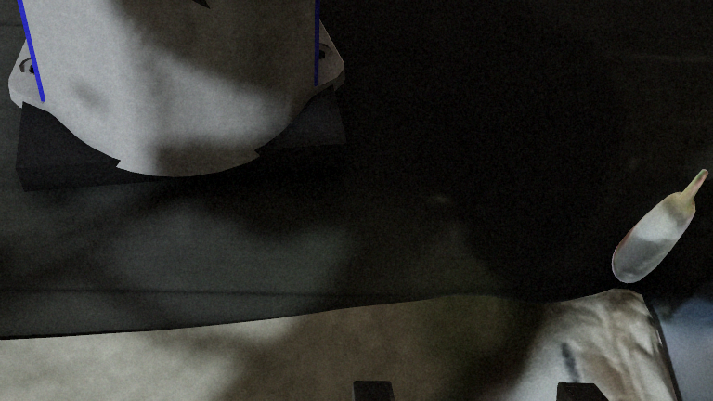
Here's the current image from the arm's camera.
Prompt: Along the viewing direction, how far away is pixel (380, 252)? Measure in mm. Just the number.
Response: 401

Prompt: distance from camera to pixel (27, 124)? Measure in mm. Just the number.
Response: 405

Prompt: Determine whether pixel (494, 254) is positioned at a distance of less than 300mm from the camera. Yes or no?
Response: No

Prompt: Depth of pixel (626, 22) from the viewer? Measure in mm. Just the number.
Response: 547

